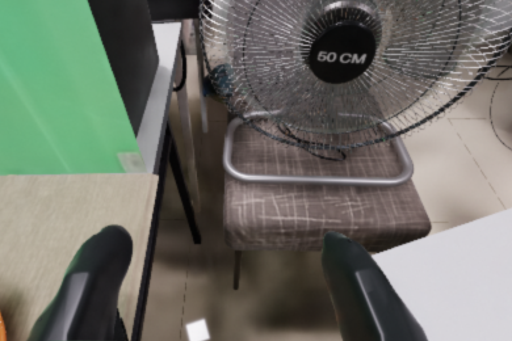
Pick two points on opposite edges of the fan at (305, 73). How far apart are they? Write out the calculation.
True size ≈ 48.4 cm
Edges: (207, 73), (489, 73)
Size in the image = 489 − 207 = 282 px
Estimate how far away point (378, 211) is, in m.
0.668
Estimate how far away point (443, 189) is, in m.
1.240
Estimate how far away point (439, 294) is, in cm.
25.8
